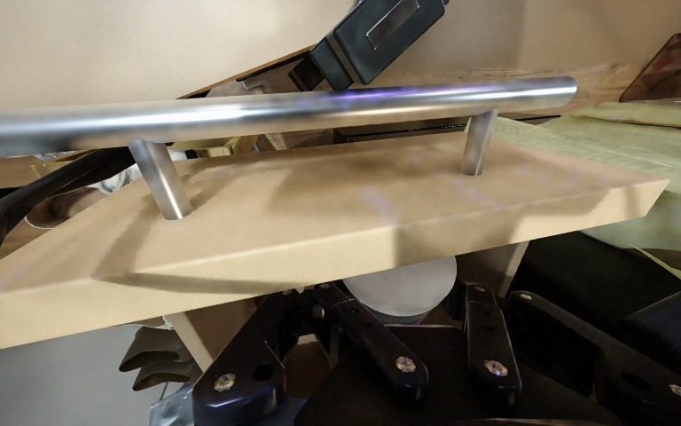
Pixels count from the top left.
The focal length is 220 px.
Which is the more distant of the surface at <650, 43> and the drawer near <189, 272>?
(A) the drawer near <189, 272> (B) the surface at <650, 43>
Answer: B
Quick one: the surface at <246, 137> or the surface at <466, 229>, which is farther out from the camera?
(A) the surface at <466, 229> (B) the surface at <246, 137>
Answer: B
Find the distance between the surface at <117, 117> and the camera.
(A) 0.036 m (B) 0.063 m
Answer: B
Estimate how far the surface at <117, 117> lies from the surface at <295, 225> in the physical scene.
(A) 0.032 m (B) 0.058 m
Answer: B
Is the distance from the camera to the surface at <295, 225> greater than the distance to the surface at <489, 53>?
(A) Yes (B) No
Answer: B
